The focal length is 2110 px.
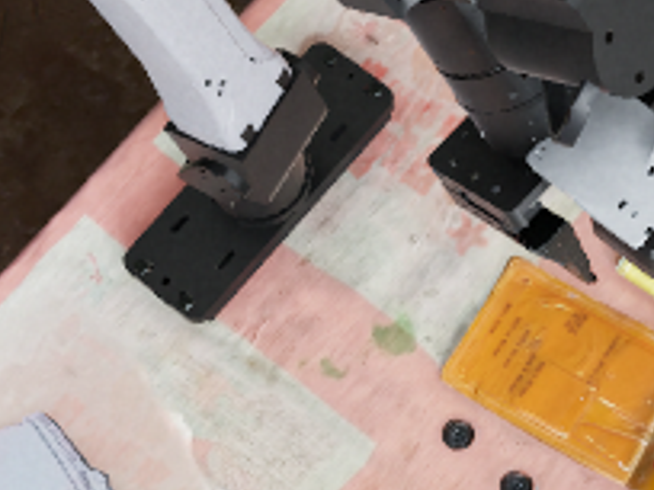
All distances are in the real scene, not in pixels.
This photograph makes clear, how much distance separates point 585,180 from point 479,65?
0.07 metres

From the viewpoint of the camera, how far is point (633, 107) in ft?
3.00

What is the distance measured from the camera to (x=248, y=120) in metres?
1.21

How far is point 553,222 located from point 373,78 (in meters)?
0.45

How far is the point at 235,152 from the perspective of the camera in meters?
1.21

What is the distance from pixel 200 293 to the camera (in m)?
1.34

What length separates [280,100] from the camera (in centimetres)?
121.9

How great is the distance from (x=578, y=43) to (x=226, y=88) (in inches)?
15.43

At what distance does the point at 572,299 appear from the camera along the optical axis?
1326 millimetres

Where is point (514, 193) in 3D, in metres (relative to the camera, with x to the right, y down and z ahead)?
(0.083, -0.023, 0.930)

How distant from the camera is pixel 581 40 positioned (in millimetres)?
818

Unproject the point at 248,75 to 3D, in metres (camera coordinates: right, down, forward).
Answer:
(-0.044, -0.096, 1.190)

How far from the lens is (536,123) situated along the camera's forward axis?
3.024ft
